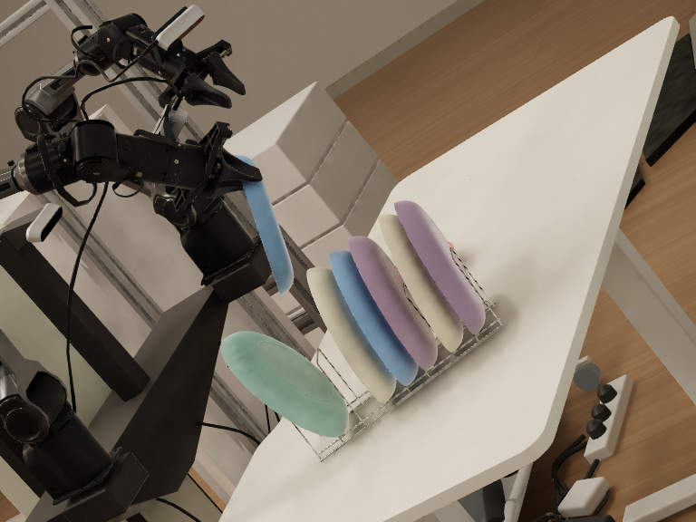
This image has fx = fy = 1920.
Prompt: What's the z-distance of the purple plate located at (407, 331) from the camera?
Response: 2.40 m.

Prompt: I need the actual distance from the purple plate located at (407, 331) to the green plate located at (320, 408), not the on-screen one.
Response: 0.16 m.

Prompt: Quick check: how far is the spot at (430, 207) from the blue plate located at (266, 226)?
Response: 0.68 m.

